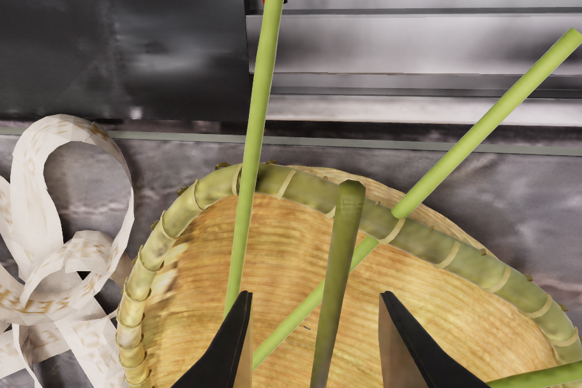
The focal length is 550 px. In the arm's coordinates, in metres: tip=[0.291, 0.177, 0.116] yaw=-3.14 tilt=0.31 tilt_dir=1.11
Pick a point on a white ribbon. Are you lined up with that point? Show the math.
White ribbon: at (30, 221)
Going straight down, the gripper lands at: (329, 206)
Gap right in the image ≈ -0.133 m
Gap up in the image ≈ -0.043 m
Image right, in the arm's axes = (cos(yaw), sin(yaw)) = (cos(-3.14), sin(-3.14)) = (-1.000, -0.002)
Image up, in the arm's axes = (-sin(yaw), cos(yaw)) = (0.002, -1.000)
Move = gap right × image right + gap up × image up = -0.133 × (-1.000, -0.002) + (-0.043) × (0.002, -1.000) = (0.133, 0.043) m
Target = tip + move = (0.291, 0.177) + (0.133, 0.043) = (0.424, 0.220) m
Length of the move = √(0.133² + 0.043²) = 0.140 m
Lined up (within 0.02 m)? 0.140 ≥ 0.02, so no
